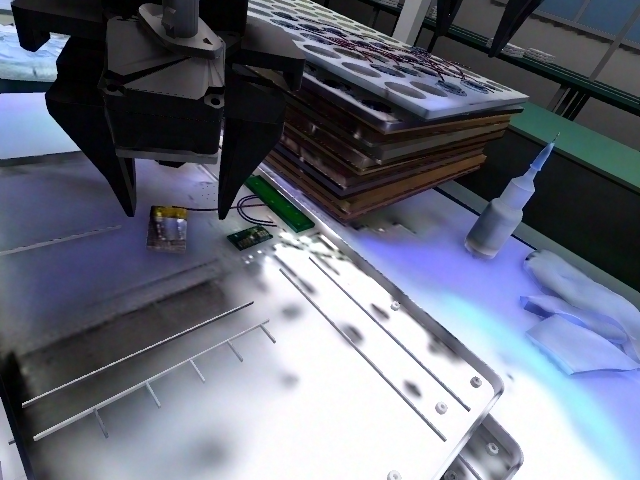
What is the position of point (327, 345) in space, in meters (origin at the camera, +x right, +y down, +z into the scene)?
(0.004, 0.054, 0.192)

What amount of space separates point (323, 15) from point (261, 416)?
0.545 metres

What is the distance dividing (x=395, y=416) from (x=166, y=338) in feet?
0.360

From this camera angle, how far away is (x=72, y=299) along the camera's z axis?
17.3cm

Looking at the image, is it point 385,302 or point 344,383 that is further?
point 385,302

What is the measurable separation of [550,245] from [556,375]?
190 mm

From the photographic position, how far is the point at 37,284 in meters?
0.174

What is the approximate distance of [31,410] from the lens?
135 mm

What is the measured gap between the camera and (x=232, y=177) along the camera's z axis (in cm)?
19.1

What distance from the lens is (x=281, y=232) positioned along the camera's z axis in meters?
0.254

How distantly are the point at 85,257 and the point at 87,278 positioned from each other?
0.050ft

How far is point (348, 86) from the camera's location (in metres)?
0.302

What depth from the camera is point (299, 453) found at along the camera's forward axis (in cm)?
14.8

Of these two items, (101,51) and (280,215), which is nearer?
(101,51)

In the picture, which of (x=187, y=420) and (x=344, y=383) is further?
(x=344, y=383)

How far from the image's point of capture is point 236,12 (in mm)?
150

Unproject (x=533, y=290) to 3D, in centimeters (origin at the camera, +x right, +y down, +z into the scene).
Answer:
(17.6, 4.2, 31.0)
